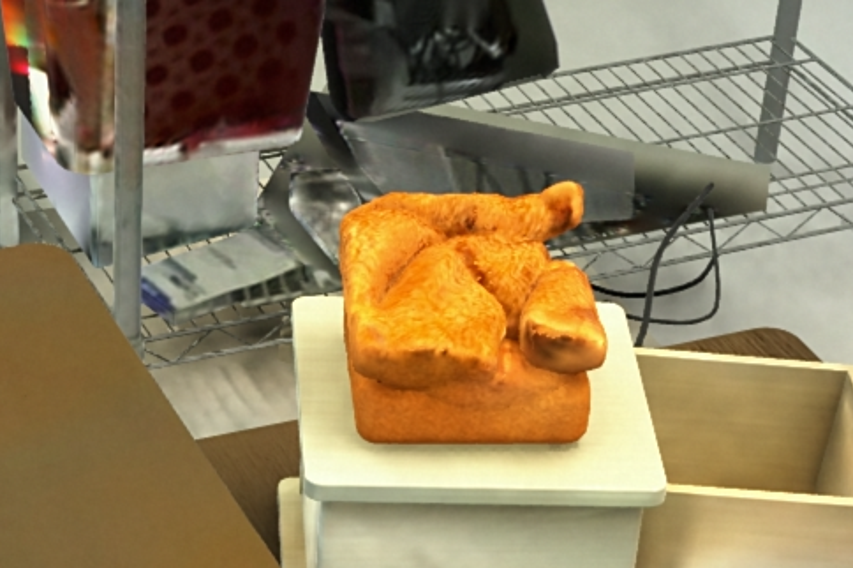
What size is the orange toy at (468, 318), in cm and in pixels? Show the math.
Physical size: about 10.6 cm
Edges: (343, 326), (597, 311)
Size in pixels = sqrt((597 - 343)^2 + (326 - 311)^2) = 254 px
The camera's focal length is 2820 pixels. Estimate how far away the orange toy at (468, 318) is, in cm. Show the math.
Distance = focal length * physical size / size in pixels = 2820 * 10.6 / 254 = 117.7 cm
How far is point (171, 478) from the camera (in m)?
1.131
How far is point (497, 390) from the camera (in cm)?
116.2
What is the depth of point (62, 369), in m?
1.193
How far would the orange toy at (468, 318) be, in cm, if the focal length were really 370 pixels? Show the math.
Distance = focal length * physical size / size in pixels = 370 * 10.6 / 254 = 15.4 cm
